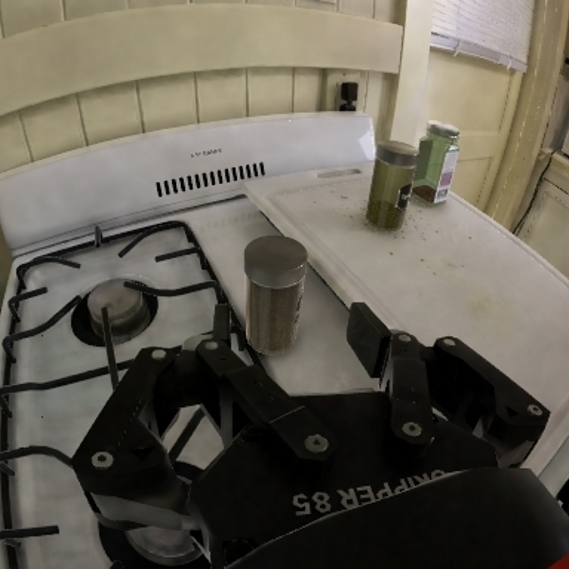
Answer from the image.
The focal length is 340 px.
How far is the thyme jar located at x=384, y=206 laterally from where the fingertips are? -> Right by 13.1 cm
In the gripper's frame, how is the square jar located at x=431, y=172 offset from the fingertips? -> Right by 22.1 cm, up by 7.4 cm, forward by 21.8 cm
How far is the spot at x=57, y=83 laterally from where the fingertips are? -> Left by 24.2 cm
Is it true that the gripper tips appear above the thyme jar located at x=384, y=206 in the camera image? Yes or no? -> No
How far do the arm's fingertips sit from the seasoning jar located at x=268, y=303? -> About 6.5 cm
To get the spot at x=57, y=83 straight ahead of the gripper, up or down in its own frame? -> Up
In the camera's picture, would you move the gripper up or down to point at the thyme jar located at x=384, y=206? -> Up
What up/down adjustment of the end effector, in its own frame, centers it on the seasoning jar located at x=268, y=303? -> Down by 2.1 cm
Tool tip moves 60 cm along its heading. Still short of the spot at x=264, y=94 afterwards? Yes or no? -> No
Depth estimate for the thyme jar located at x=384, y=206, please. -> About 32.0 cm
